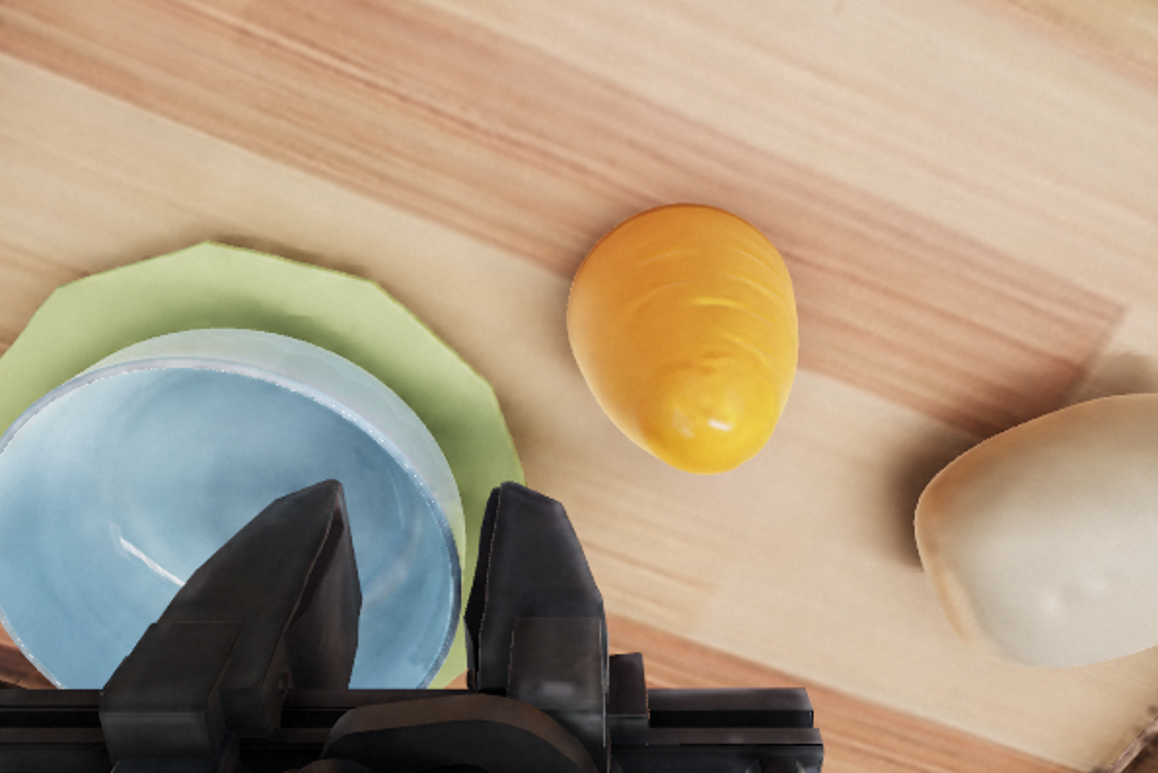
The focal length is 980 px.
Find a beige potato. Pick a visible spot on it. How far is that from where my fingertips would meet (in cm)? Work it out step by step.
Where the fingertips would meet: at (429, 539), depth: about 15.1 cm
Beige potato: at (999, 522), depth: about 14.6 cm
Forward = object depth - fingertip depth = 14.6 - 15.1 = -0.5 cm
Right of the fingertips: about 8.6 cm
Down from the fingertips: about -0.3 cm
Total distance = sqrt(forward^2 + right^2 + down^2) = sqrt((-0.5)^2 + 8.6^2 + (-0.3)^2) = 8.6 cm
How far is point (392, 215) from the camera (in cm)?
15.6
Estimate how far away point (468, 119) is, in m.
0.150
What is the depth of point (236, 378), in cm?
16.1
